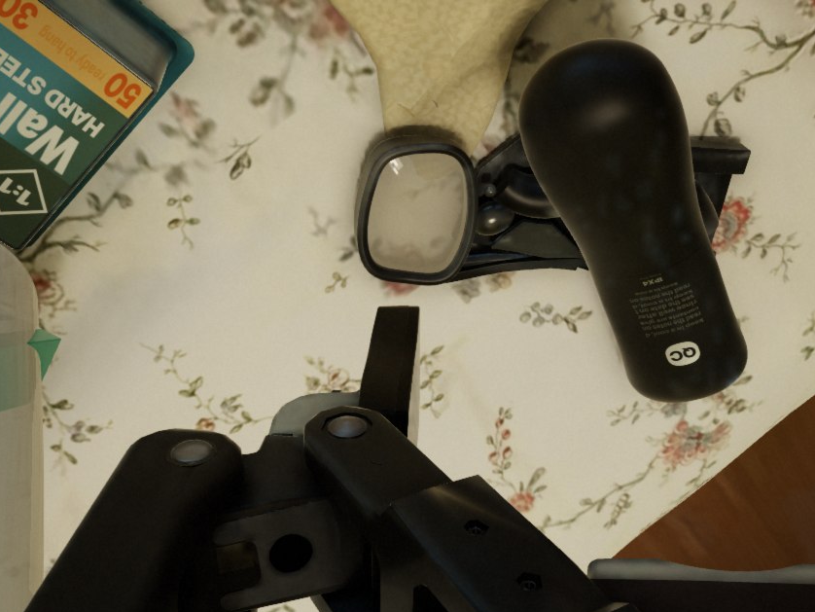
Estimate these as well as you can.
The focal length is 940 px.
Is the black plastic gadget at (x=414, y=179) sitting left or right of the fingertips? Left
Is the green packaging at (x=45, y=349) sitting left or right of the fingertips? Left
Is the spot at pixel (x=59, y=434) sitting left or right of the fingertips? Left
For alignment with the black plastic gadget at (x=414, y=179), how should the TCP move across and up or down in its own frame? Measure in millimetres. 45 mm left, 23 mm down
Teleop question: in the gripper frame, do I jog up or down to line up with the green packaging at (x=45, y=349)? Down
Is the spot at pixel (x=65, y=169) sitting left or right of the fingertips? Left
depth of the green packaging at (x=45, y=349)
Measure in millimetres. Approx. 321 mm
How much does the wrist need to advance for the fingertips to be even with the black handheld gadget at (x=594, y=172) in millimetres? Approx. 133 mm
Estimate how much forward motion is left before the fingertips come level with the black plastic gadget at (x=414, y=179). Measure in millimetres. Approx. 176 mm
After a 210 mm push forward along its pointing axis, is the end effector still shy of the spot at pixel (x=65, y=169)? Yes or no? No
